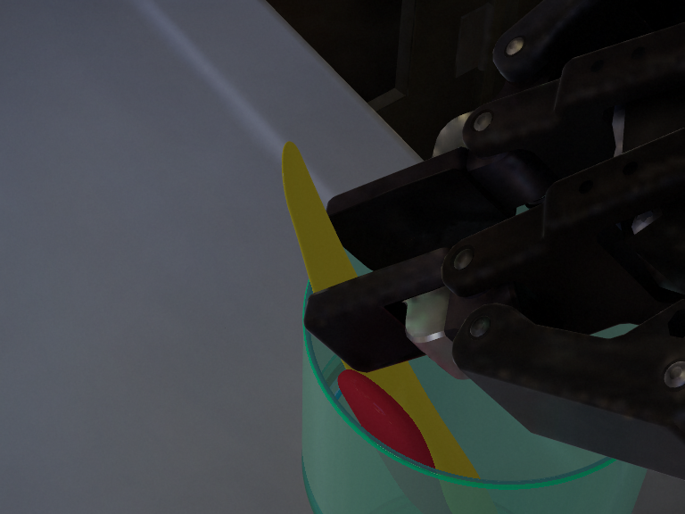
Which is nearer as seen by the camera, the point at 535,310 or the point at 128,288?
the point at 535,310

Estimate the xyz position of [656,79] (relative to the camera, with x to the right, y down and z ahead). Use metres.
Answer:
(0.058, -0.033, 0.312)

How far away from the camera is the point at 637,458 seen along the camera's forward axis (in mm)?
294

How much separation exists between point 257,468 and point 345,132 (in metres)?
0.135

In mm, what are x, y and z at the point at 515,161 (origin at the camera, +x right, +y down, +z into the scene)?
(35, -19, 343)

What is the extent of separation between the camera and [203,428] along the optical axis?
20.35 inches

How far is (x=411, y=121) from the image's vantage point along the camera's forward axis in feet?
5.338

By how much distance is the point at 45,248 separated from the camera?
557 mm

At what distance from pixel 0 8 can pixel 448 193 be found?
1.052 ft

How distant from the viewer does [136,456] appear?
510mm

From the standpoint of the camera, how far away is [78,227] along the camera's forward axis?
0.563 meters

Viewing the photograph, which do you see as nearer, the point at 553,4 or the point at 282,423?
the point at 553,4

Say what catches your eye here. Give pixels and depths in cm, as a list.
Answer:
- yellow plastic knife [317, 244]: 35.3 cm
- red plastic spoon [369, 405]: 34.3 cm

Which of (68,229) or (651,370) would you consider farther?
(68,229)

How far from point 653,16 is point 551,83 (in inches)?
1.55

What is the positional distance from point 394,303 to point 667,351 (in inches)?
3.34

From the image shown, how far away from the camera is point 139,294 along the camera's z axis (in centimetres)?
54.7

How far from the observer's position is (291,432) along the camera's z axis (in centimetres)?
51.7
